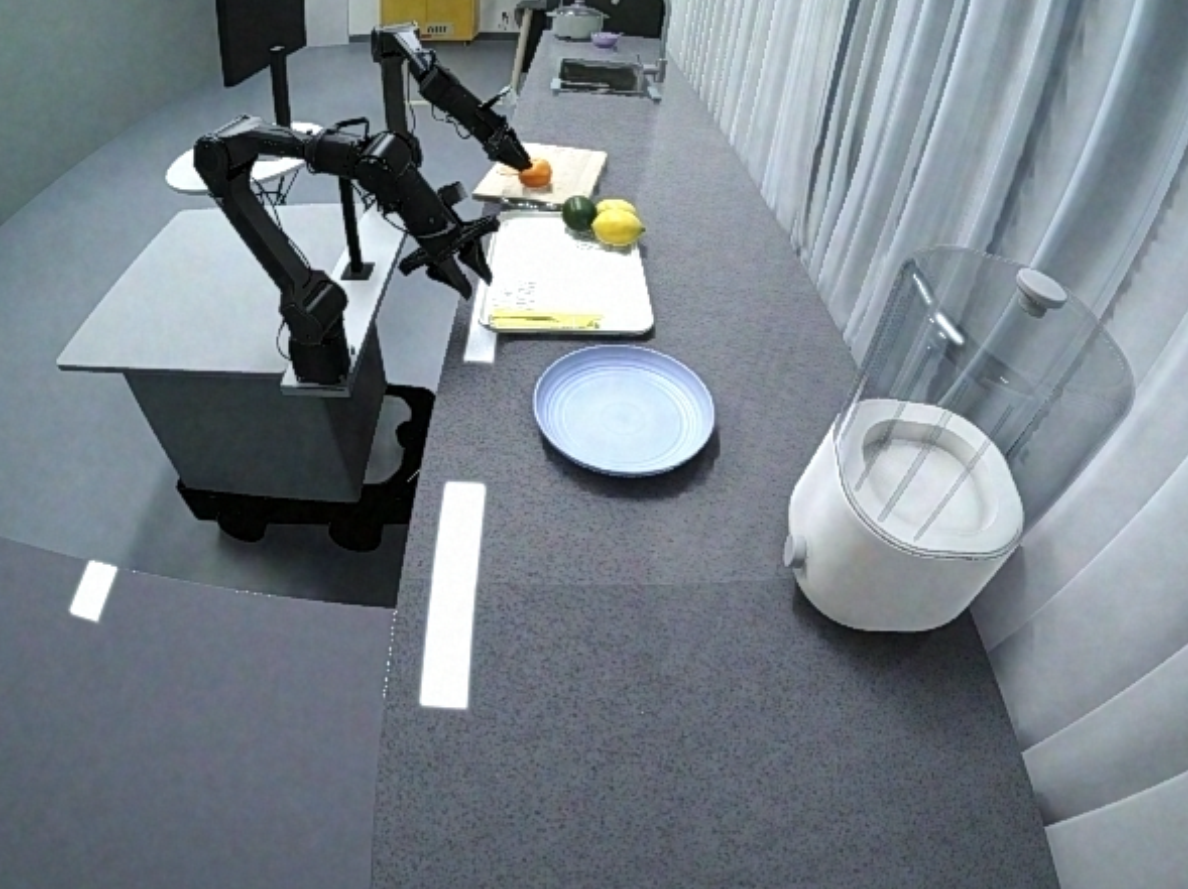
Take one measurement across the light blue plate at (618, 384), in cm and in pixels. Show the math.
Physical size ~ 21.8 cm
Edge pixels: (535, 411), (713, 411)
Apparent size = 713 - 535 = 178 px
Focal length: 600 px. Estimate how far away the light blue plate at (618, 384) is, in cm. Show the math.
Depth = focal length * physical size / apparent size = 600 * 21.8 / 178 = 73.5 cm
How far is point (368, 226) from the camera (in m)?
1.236
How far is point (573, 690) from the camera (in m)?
0.480
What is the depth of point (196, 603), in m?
0.462
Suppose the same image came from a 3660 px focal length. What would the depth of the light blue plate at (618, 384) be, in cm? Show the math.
Depth = focal length * physical size / apparent size = 3660 * 21.8 / 178 = 448.2 cm
